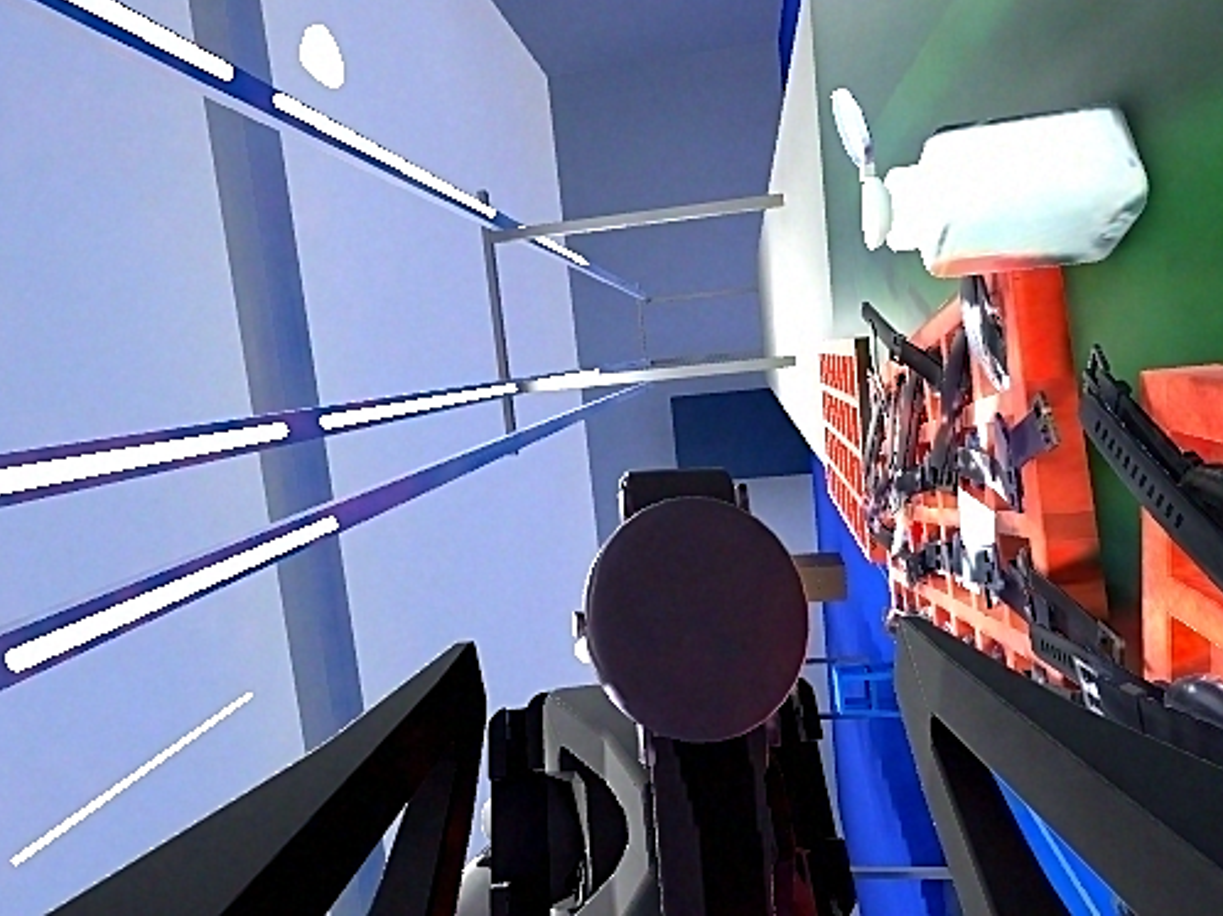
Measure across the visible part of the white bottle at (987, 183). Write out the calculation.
Actual span ~ 7.3 cm
Opposite edges: (983, 272), (991, 118)
Span in the image = sqrt((991 - 983)**2 + (272 - 118)**2) = 154 px
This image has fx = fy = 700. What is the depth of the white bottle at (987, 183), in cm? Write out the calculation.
Depth = focal length * actual span / span in the image = 700 * 7.3 / 154 = 33.2 cm
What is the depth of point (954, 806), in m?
0.09
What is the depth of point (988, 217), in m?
0.33
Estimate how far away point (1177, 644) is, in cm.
28.1
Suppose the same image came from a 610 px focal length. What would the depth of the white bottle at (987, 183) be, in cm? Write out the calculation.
Depth = focal length * actual span / span in the image = 610 * 7.3 / 154 = 28.9 cm
